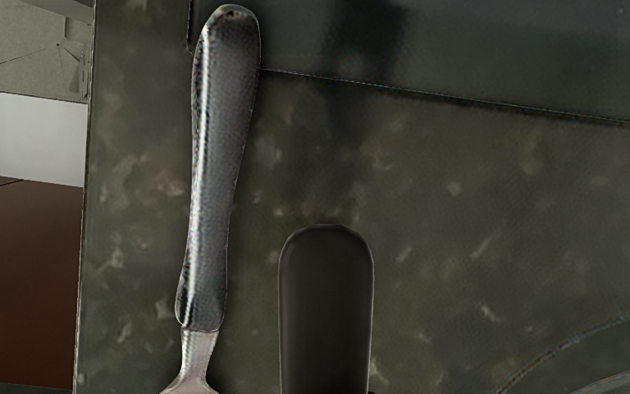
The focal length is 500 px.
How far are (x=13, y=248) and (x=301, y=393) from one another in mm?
562

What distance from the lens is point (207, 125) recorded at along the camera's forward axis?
0.162 metres

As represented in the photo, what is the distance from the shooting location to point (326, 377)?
0.096 metres

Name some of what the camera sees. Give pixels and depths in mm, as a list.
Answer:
- small knife [316,346]: 95 mm
- steel spoon [203,299]: 172 mm

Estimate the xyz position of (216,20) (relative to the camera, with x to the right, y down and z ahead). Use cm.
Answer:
(-3.1, -5.5, 15.7)

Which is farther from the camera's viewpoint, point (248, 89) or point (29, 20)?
point (29, 20)

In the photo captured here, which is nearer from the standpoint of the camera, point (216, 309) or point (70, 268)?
point (216, 309)

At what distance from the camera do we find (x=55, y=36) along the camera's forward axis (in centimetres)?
79.9

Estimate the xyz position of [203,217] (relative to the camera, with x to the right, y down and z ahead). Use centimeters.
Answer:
(-3.7, 0.7, 16.7)

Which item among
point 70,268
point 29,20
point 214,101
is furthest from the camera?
point 29,20

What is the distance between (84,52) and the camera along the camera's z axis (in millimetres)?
805

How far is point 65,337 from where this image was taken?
38.3cm

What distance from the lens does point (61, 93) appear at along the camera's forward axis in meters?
0.816

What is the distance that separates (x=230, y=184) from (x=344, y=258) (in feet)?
0.273

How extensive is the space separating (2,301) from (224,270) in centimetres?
35.2

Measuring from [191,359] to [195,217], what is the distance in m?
0.053

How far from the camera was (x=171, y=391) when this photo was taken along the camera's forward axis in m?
0.187

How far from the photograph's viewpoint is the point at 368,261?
94 millimetres
